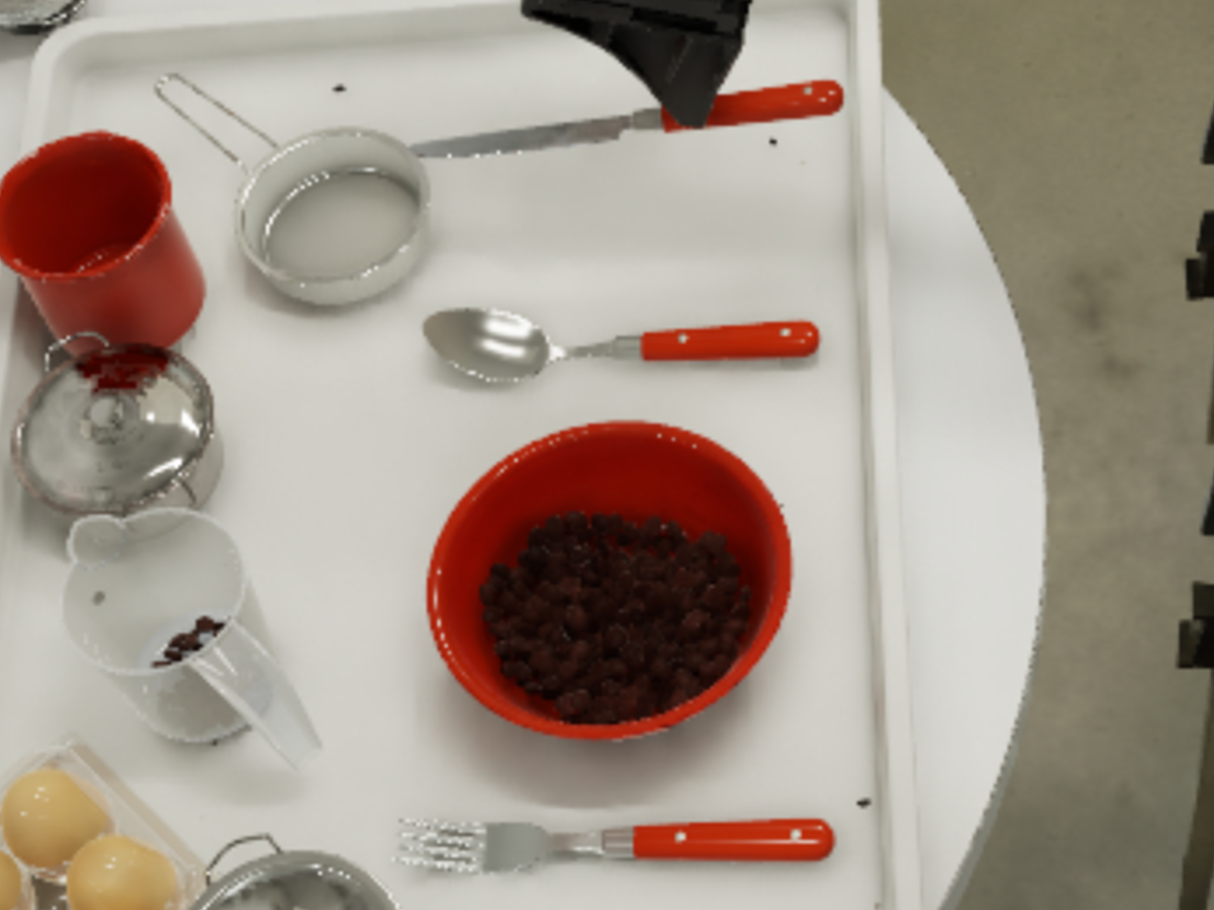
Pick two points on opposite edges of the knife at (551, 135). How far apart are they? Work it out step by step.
Actual span ~ 12.7 cm
Edge pixels: (412, 155), (671, 118)
Apparent span = sqrt((671 - 412)**2 + (155 - 118)**2) = 262 px
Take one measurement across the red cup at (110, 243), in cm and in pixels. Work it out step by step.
Actual span ~ 7.9 cm
Edge pixels: (21, 276), (177, 220)
Apparent span = sqrt((177 - 21)**2 + (276 - 220)**2) = 166 px
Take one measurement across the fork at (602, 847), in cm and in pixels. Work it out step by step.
Actual span ~ 19.0 cm
Edge pixels: (399, 847), (832, 847)
Apparent span = 832 - 399 = 433 px
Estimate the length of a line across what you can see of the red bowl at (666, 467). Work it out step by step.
Actual span ~ 16.1 cm
Edge pixels: (427, 579), (790, 579)
Apparent span = 790 - 427 = 363 px
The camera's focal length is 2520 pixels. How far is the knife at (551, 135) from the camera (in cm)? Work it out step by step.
Distance = focal length * actual span / apparent span = 2520 * 12.7 / 262 = 122.2 cm
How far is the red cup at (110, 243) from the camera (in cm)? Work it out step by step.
Distance = focal length * actual span / apparent span = 2520 * 7.9 / 166 = 119.9 cm
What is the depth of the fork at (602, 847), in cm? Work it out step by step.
Distance = focal length * actual span / apparent span = 2520 * 19.0 / 433 = 110.6 cm
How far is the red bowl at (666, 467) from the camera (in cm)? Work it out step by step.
Distance = focal length * actual span / apparent span = 2520 * 16.1 / 363 = 111.8 cm
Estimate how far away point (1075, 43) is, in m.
2.26
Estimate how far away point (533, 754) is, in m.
1.13
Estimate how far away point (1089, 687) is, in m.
1.94
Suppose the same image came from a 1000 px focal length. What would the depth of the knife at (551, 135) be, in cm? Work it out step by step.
Distance = focal length * actual span / apparent span = 1000 * 12.7 / 262 = 48.5 cm
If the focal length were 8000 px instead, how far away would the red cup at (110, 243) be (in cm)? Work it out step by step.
Distance = focal length * actual span / apparent span = 8000 * 7.9 / 166 = 380.7 cm
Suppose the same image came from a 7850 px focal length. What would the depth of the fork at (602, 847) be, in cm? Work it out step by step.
Distance = focal length * actual span / apparent span = 7850 * 19.0 / 433 = 344.5 cm
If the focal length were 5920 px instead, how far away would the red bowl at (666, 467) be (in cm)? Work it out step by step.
Distance = focal length * actual span / apparent span = 5920 * 16.1 / 363 = 262.6 cm
